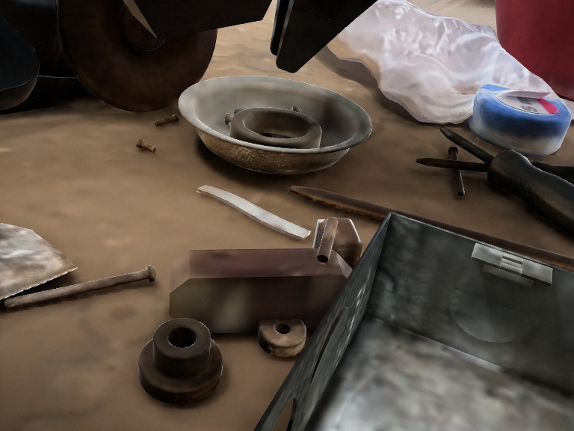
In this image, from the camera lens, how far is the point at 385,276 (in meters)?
0.195

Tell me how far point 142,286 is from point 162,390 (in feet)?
0.177

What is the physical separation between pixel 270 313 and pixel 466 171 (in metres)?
0.184

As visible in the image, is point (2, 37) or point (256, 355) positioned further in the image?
point (256, 355)

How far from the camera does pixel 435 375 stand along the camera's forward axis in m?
0.184

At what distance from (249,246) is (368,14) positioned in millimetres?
268

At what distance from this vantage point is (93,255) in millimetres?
216

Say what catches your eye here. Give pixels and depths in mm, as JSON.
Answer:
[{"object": "white strip", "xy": [265, 218], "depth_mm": 250}, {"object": "round metal dish", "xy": [327, 106], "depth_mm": 338}, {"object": "blue roll", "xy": [519, 118], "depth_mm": 346}, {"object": "dark green screwdriver", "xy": [546, 186], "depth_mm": 279}, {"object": "dark flanged bushing", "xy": [177, 344], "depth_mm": 172}]

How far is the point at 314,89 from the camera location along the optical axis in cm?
34.4

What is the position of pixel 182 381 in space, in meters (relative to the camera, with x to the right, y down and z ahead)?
(-0.030, 0.048, 0.162)

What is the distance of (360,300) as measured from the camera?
0.601 ft

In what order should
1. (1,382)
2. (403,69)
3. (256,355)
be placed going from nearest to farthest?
1. (1,382)
2. (256,355)
3. (403,69)

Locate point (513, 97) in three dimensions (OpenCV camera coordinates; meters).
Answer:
(0.150, -0.078, 0.374)

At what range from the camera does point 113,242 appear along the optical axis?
22.5 cm

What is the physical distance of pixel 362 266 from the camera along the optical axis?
16.3 cm

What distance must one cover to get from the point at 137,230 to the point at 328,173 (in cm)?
11.1

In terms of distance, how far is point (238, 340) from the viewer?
0.617 ft

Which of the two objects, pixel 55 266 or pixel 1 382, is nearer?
pixel 1 382
